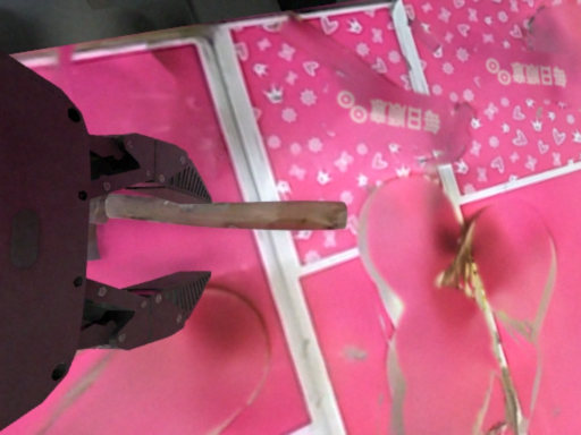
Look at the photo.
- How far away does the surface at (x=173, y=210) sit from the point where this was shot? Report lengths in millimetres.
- 221 mm.
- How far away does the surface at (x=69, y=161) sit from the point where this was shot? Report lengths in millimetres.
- 66 mm.
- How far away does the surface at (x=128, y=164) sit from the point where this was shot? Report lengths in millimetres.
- 116 mm.
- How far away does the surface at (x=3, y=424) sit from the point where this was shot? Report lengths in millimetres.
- 50 mm.
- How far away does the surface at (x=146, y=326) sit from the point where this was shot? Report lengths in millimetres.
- 118 mm.
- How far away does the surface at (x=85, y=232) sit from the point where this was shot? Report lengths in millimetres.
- 70 mm.
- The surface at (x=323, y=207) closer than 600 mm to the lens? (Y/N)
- Y.
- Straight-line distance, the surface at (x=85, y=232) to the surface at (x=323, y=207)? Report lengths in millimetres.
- 202 mm.
